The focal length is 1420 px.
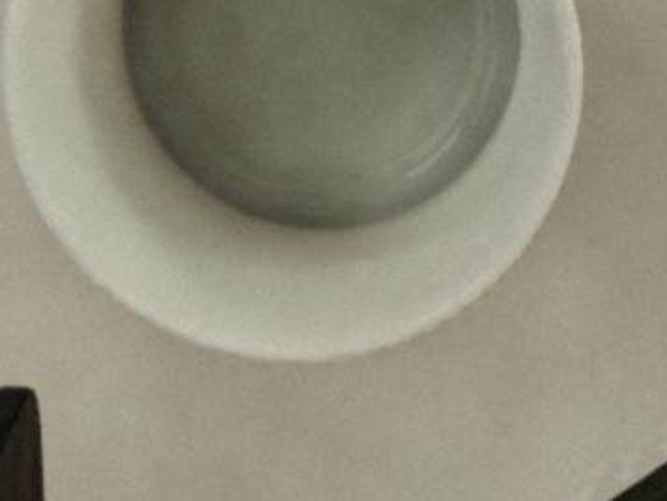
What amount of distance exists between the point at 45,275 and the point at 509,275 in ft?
0.351

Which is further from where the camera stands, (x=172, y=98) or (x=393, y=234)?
(x=172, y=98)

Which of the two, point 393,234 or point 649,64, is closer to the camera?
point 393,234

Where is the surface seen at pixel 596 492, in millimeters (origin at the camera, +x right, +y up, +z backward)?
(62, -57, -335)

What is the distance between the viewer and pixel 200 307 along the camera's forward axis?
0.242m

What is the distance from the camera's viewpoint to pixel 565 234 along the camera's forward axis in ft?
1.047

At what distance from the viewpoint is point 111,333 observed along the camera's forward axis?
0.332 m

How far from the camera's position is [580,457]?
333 millimetres

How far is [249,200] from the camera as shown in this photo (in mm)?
312

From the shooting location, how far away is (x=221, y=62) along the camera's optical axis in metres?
0.308

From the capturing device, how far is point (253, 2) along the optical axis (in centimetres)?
30.4

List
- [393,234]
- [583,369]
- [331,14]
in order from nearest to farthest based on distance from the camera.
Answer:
1. [393,234]
2. [331,14]
3. [583,369]

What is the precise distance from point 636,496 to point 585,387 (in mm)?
722

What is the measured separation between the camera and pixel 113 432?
338mm

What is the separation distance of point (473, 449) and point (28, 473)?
0.848 ft

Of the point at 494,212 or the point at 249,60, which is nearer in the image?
the point at 494,212

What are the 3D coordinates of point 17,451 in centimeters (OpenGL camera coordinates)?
(-1.8, -1.1, -7.9)

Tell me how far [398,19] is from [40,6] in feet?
0.319

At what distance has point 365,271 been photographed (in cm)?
26.0

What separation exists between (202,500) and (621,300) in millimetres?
110

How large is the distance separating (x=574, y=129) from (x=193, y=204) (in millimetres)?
93

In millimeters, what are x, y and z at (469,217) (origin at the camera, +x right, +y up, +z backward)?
(24, 6, -250)

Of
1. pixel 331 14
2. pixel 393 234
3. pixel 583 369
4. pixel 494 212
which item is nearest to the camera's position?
pixel 494 212
